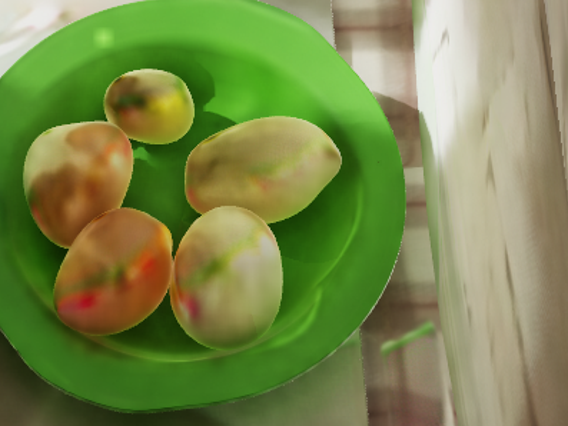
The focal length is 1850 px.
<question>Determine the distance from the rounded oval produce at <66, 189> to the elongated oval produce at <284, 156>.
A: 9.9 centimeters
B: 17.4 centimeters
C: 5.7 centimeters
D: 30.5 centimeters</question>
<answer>A</answer>
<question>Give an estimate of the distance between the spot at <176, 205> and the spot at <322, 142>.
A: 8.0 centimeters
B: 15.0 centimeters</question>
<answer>A</answer>
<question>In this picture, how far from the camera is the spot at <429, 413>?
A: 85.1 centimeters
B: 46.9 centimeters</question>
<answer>A</answer>
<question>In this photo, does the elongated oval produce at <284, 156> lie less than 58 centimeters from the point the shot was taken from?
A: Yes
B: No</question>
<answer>B</answer>
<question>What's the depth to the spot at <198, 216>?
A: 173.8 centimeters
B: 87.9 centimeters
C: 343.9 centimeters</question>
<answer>B</answer>
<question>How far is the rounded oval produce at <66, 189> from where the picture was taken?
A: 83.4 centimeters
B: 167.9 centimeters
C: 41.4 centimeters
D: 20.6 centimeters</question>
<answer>A</answer>
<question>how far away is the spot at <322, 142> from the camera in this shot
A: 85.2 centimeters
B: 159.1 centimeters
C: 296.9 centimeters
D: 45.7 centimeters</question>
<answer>A</answer>
